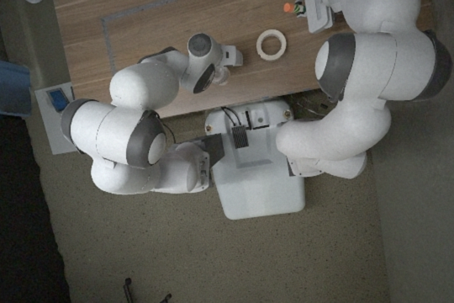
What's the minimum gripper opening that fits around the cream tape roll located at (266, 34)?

Approximately 0.111 metres.

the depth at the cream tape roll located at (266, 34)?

Estimated at 1.065 metres.

